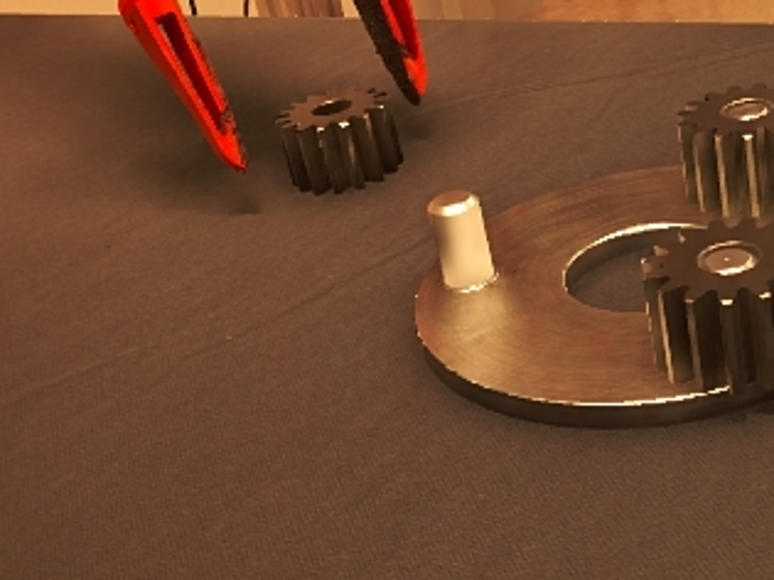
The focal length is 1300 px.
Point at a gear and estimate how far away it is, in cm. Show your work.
Position in the image: (310, 141)
Edges: (285, 153), (395, 127)
Apparent size = √((395 − 285)² + (153 − 127)²) = 113 px
Physical size ≈ 4.1 cm
Distance = focal length × physical size / apparent size = 1300 × 4.1 / 113 = 47.2 cm
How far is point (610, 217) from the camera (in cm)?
39.7
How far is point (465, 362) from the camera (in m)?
0.337
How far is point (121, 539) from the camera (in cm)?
30.9
